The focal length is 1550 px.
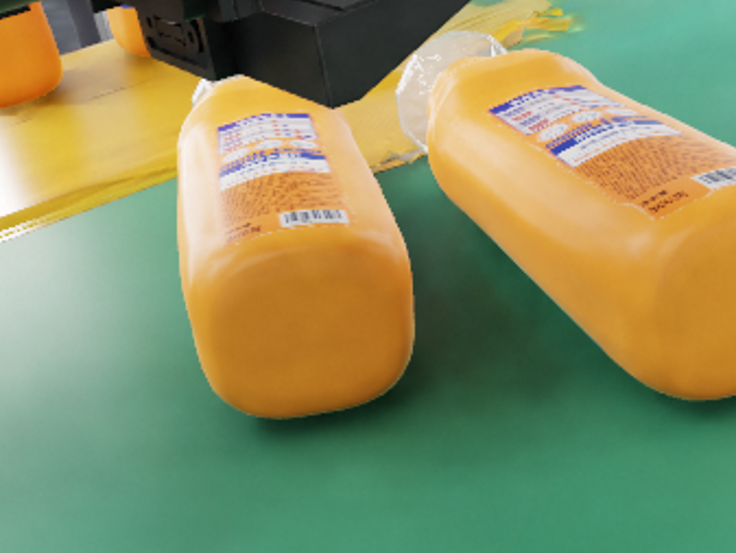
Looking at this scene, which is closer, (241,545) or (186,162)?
(241,545)

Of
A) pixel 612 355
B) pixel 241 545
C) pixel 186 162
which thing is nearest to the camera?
pixel 241 545

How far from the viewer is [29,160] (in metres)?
0.899

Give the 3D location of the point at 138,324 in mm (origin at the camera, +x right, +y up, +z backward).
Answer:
(-100, -21, -673)

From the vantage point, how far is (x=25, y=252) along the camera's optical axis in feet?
2.556

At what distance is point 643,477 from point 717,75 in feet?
1.251

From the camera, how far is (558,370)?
1.861 feet

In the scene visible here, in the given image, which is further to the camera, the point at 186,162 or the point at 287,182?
the point at 186,162

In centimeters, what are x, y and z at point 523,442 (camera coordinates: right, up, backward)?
(5.2, -5.6, -52.7)

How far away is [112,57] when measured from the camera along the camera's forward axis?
3.531 feet

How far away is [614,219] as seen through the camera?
0.517 meters

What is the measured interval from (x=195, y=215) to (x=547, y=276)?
13.9cm

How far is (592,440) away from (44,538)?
0.189 m

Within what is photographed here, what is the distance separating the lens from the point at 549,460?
1.685 feet

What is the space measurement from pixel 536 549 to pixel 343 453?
9.5 centimetres

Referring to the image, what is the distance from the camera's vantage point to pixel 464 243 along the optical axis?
686mm

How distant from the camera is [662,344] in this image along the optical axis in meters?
0.504
